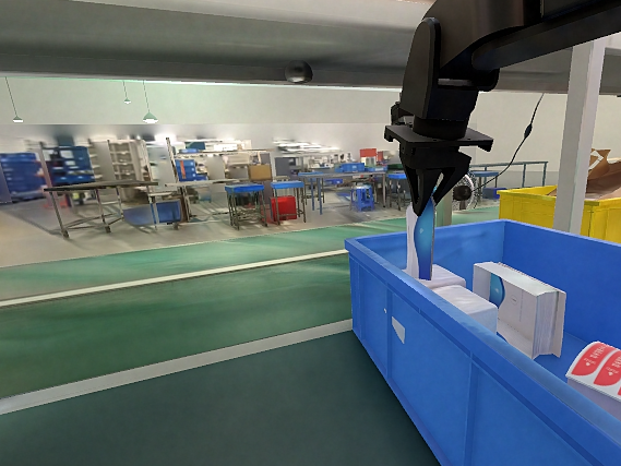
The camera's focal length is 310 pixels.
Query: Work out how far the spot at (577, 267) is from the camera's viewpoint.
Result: approx. 42.2 cm
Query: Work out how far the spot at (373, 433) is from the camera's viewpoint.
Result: approx. 33.2 cm
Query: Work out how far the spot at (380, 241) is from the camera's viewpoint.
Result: approx. 51.6 cm
